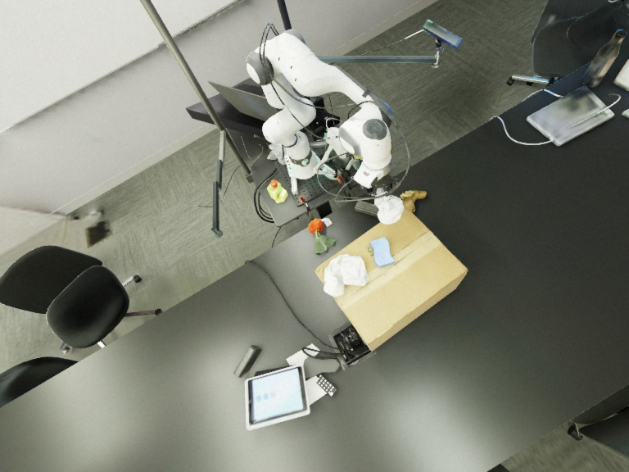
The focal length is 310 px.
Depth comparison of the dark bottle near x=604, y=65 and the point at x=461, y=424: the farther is the dark bottle near x=604, y=65.
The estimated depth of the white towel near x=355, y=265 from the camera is 1.18 m.
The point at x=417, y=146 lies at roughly 2.56 m from the camera.
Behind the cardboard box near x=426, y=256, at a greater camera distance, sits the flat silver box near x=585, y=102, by 0.39 m.
